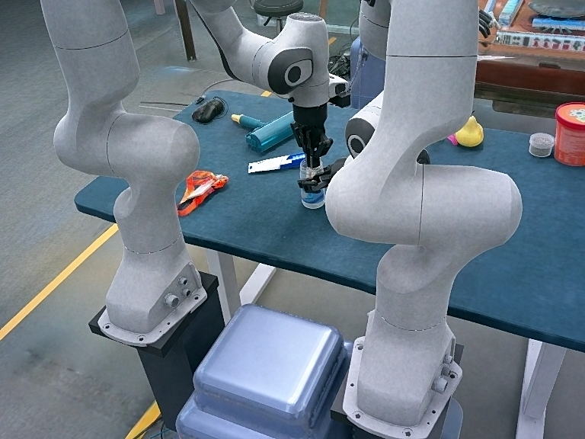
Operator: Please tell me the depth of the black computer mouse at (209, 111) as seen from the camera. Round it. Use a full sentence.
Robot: The distance from the camera to the black computer mouse at (209, 111) is 1.7 m.
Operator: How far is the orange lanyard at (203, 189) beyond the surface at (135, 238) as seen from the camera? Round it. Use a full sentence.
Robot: Depth-wise, the orange lanyard at (203, 189) exceeds the surface at (135, 238) by 0.4 m.
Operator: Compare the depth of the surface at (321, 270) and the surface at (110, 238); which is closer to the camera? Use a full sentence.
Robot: Of the surface at (321, 270) and the surface at (110, 238), nearest the camera position is the surface at (321, 270).
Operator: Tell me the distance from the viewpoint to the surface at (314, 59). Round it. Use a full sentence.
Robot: The surface at (314, 59) sits 1.1 m from the camera.
